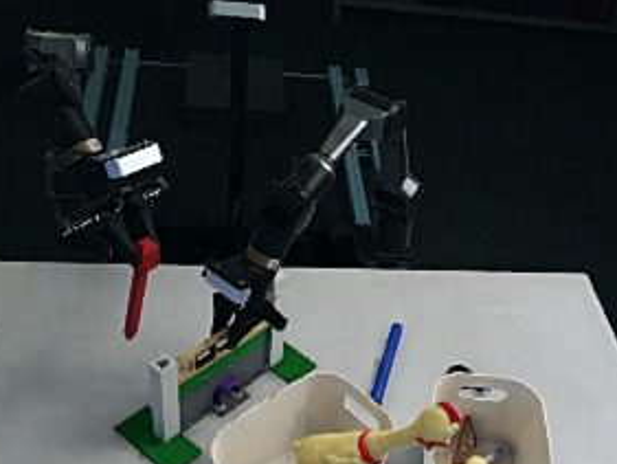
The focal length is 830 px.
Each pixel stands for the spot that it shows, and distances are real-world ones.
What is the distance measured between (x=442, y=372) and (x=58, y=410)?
0.65 meters

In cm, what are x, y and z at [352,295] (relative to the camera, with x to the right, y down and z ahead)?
(8.8, 12.6, 162.8)

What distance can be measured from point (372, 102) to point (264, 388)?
514 mm

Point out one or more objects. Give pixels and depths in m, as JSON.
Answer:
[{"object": "trellis", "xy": [218, 352], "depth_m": 1.320}, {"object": "dark grey board", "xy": [200, 399], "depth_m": 1.346}, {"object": "fence", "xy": [154, 434], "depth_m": 1.324}, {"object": "yellow rubber chicken", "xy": [317, 462], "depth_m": 1.124}]

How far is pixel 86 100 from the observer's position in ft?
6.80

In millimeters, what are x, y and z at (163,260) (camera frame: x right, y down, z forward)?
(-318, 67, 1911)

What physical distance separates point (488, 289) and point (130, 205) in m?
0.82

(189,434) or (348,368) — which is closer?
(189,434)

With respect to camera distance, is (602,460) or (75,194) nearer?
(602,460)

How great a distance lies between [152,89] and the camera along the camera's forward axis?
2190 millimetres

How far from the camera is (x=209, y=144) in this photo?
6.631 ft

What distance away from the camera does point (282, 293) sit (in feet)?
4.46

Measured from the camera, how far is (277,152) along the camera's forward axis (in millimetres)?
2021

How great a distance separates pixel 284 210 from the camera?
1.24 meters

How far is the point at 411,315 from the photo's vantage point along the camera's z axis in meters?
1.60

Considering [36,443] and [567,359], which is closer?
[36,443]

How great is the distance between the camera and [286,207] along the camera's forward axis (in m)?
1.24

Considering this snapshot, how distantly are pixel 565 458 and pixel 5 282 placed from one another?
1047mm
